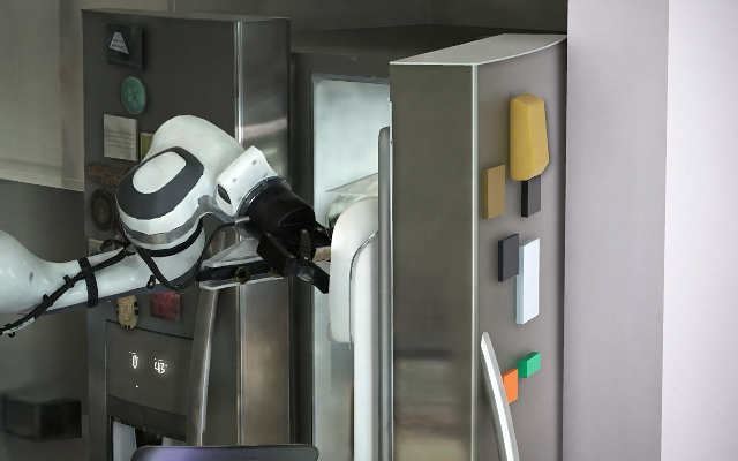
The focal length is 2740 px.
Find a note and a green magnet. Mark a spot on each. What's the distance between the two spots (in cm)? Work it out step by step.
Note: at (117, 146), depth: about 402.3 cm
Green magnet: at (129, 89), depth: about 397.8 cm
Gap across the image: about 8.5 cm
Depth gap = 402.3 - 397.8 = 4.5 cm
Straight-line distance = sqrt(gap across the image^2 + depth gap^2) = sqrt(8.5^2 + 4.5^2) = 9.6 cm
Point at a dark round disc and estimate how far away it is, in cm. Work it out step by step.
Location: (103, 219)
Edge pixels: (102, 189), (102, 231)
Apparent span = 231 - 189 = 42 px
Real span: about 6.4 cm
Distance = focal length * real span / apparent span = 2740 * 6.4 / 42 = 417.5 cm
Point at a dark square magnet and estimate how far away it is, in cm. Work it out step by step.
Location: (130, 38)
Edge pixels: (125, 25), (125, 67)
Apparent span = 67 - 25 = 42 px
Real span: about 6.2 cm
Distance = focal length * real span / apparent span = 2740 * 6.2 / 42 = 404.5 cm
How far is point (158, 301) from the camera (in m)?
3.966
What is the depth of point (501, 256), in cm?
309.4
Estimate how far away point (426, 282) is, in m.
3.053
